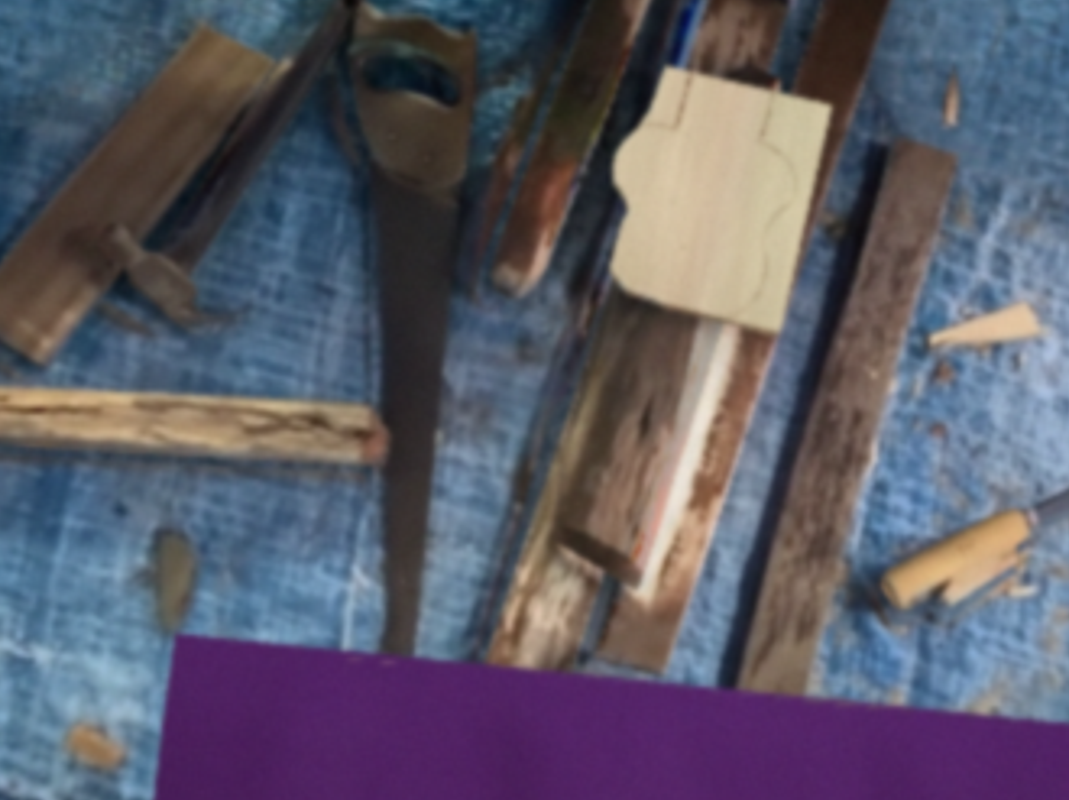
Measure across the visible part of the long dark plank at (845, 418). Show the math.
Actual size ~ 5.1 cm
Opposite edges: (820, 411), (887, 430)
Apparent size = sqrt((887 - 820)**2 + (430 - 411)**2) = 70 px
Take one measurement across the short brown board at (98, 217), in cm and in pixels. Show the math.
Actual size ~ 28.8 cm
Opposite edges: (0, 345), (233, 42)
Apparent size = sqrt((233 - 0)**2 + (345 - 42)**2) = 382 px
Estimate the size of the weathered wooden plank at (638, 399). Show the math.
Actual size ~ 19.1 cm
Opposite edges: (588, 559), (667, 309)
Apparent size = sqrt((667 - 588)**2 + (559 - 309)**2) = 262 px
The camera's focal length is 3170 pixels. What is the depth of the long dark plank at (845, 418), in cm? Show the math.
Distance from the camera = focal length * actual size / apparent size = 3170 * 5.1 / 70 = 231.0 cm
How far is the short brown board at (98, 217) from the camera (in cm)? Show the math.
Distance from the camera = focal length * actual size / apparent size = 3170 * 28.8 / 382 = 239.0 cm
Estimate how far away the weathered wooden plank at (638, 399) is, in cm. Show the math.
Distance from the camera = focal length * actual size / apparent size = 3170 * 19.1 / 262 = 231.1 cm
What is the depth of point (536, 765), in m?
1.63
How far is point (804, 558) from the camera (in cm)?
229.8
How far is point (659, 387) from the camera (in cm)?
229.5
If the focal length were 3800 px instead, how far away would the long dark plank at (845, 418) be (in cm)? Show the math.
Distance from the camera = focal length * actual size / apparent size = 3800 * 5.1 / 70 = 276.9 cm
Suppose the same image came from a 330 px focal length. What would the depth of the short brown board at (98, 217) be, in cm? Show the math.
Distance from the camera = focal length * actual size / apparent size = 330 * 28.8 / 382 = 24.9 cm
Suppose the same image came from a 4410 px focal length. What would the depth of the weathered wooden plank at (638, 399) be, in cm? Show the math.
Distance from the camera = focal length * actual size / apparent size = 4410 * 19.1 / 262 = 321.5 cm
